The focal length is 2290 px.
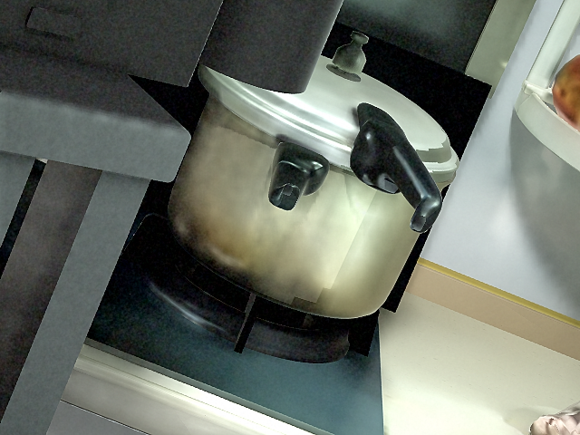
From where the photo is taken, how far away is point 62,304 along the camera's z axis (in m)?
1.606

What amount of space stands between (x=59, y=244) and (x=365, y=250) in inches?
26.95

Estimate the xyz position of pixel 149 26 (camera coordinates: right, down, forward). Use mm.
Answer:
(-101, -137, 1642)

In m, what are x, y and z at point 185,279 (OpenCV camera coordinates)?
(-0.106, 0.063, 2.315)

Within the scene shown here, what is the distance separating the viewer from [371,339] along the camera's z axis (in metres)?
2.397

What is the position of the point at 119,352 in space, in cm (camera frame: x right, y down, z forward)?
(-16.0, 12.6, 214.2)

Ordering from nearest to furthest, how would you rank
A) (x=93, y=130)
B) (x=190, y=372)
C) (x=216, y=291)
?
(x=93, y=130)
(x=190, y=372)
(x=216, y=291)

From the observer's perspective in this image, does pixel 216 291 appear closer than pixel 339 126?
No

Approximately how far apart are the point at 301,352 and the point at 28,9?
798mm

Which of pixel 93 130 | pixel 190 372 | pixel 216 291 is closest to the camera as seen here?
pixel 93 130

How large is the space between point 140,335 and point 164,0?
0.623 meters

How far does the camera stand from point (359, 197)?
2211 mm

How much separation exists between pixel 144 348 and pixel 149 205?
420 millimetres

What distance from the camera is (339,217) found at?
221.5cm

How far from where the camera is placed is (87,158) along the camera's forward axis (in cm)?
154.6

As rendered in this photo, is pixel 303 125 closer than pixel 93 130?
No

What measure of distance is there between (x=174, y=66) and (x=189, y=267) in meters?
0.763

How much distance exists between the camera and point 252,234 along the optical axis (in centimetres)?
222.5

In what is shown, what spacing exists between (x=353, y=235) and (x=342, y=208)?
0.032m

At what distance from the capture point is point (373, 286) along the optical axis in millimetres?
2279

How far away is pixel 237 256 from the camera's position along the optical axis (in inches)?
87.98

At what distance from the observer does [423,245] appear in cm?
258.6

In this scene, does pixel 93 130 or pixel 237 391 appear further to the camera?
pixel 237 391
